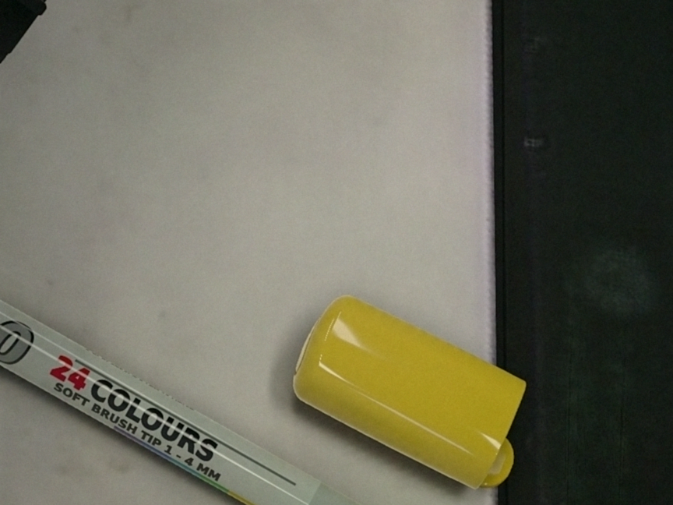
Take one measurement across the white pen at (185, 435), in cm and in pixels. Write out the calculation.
True size ≈ 1.0 cm
Endpoints: (171, 462), (199, 412)
Size in pixels = √((199 - 171)² + (462 - 412)²) = 57 px
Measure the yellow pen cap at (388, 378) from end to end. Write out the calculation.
True size ≈ 4.2 cm
Endpoints: (307, 338), (506, 438)
Size in pixels = √((506 - 307)² + (438 - 338)²) = 223 px
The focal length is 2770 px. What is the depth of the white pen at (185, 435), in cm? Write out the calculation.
Depth = focal length · true size / size in pixels = 2770 · 1.0 / 57 = 48.6 cm
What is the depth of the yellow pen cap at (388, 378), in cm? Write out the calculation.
Depth = focal length · true size / size in pixels = 2770 · 4.2 / 223 = 52.2 cm
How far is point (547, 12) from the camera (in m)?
0.601
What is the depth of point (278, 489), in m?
0.505
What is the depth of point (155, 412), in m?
0.505
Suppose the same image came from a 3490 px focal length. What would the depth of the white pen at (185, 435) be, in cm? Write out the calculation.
Depth = focal length · true size / size in pixels = 3490 · 1.0 / 57 = 61.2 cm
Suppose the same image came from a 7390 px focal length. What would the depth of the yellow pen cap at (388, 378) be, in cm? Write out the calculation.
Depth = focal length · true size / size in pixels = 7390 · 4.2 / 223 = 139.2 cm
